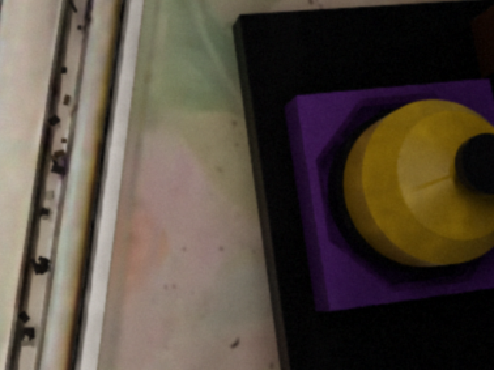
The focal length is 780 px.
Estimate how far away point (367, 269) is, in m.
0.24
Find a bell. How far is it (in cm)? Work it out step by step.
Position in the image: (388, 169)
Edges: (398, 108), (451, 266)
Apparent size = sqrt((451 - 398)^2 + (266 - 108)^2) = 167 px
True size ≈ 4.7 cm
Depth = focal length * true size / apparent size = 780 * 4.7 / 167 = 22.0 cm
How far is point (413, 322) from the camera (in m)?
0.25
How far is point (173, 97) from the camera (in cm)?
26.3
